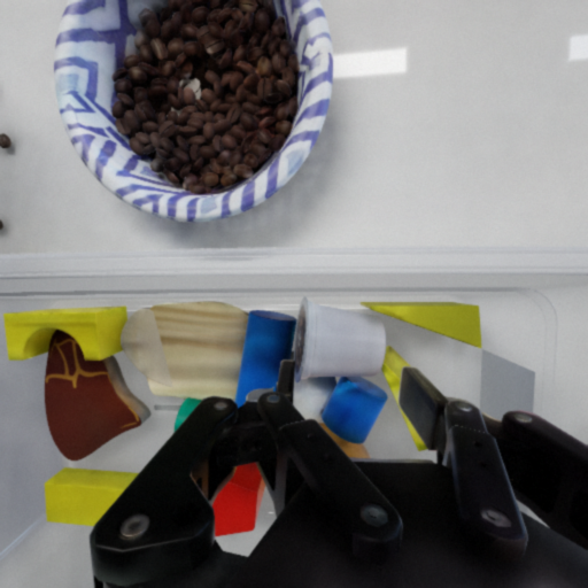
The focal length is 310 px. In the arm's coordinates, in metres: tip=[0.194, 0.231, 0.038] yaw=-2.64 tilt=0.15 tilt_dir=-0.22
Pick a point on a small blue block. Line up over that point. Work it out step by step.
Small blue block: pixel (360, 396)
Spot straight below the gripper: (344, 373)
Error right in the picture ≈ 0.010 m
Error up in the picture ≈ -0.015 m
Picture right, in the arm's axes = (cos(yaw), sin(yaw)) = (cos(-2.64), sin(-2.64)) = (-0.877, -0.481)
Picture up, in the arm's axes = (-sin(yaw), cos(yaw)) = (0.481, -0.877)
Move = error right × picture right + error up × picture up = 0.010 × (-0.877, -0.481) + (-0.015) × (0.481, -0.877) = (-0.016, 0.008) m
New position = tip + move = (0.194, 0.231) + (-0.016, 0.008) = (0.178, 0.239) m
Distance to move = √((-0.016)² + 0.008²) = 0.018 m
Lined up before moving (within 0.02 m)? 0.018 < 0.02, so yes
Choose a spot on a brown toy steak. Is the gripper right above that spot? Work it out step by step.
Brown toy steak: pixel (94, 412)
Spot straight below the gripper: (344, 373)
Error right in the picture ≈ -0.161 m
Error up in the picture ≈ -0.048 m
Picture right, in the arm's axes = (cos(yaw), sin(yaw)) = (cos(-2.64), sin(-2.64)) = (-0.877, -0.481)
Picture up, in the arm's axes = (-sin(yaw), cos(yaw)) = (0.481, -0.877)
Move = error right × picture right + error up × picture up = -0.161 × (-0.877, -0.481) + (-0.048) × (0.481, -0.877) = (0.118, 0.120) m
New position = tip + move = (0.194, 0.231) + (0.118, 0.120) = (0.312, 0.351) m
Distance to move = √(0.118² + 0.120²) = 0.168 m
Lined up (within 0.02 m)? 0.168 ≥ 0.02, so no
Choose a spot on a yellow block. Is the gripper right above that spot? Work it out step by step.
Yellow block: pixel (449, 319)
Spot straight below the gripper: (344, 373)
Error right in the picture ≈ 0.054 m
Error up in the picture ≈ 0.033 m
Picture right, in the arm's axes = (cos(yaw), sin(yaw)) = (cos(-2.64), sin(-2.64)) = (-0.877, -0.481)
Picture up, in the arm's axes = (-sin(yaw), cos(yaw)) = (0.481, -0.877)
Move = error right × picture right + error up × picture up = 0.054 × (-0.877, -0.481) + 0.033 × (0.481, -0.877) = (-0.031, -0.055) m
New position = tip + move = (0.194, 0.231) + (-0.031, -0.055) = (0.163, 0.176) m
Distance to move = √((-0.031)² + (-0.055)²) = 0.063 m
Lined up (within 0.02 m)? 0.063 ≥ 0.02, so no
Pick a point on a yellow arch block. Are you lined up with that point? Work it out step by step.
Yellow arch block: pixel (106, 327)
Spot straight below the gripper: (344, 373)
Error right in the picture ≈ -0.146 m
Error up in the picture ≈ 0.013 m
Picture right, in the arm's axes = (cos(yaw), sin(yaw)) = (cos(-2.64), sin(-2.64)) = (-0.877, -0.481)
Picture up, in the arm's axes = (-sin(yaw), cos(yaw)) = (0.481, -0.877)
Move = error right × picture right + error up × picture up = -0.146 × (-0.877, -0.481) + 0.013 × (0.481, -0.877) = (0.134, 0.059) m
New position = tip + move = (0.194, 0.231) + (0.134, 0.059) = (0.328, 0.290) m
Distance to move = √(0.134² + 0.059²) = 0.146 m
Lined up (within 0.02 m)? 0.146 ≥ 0.02, so no
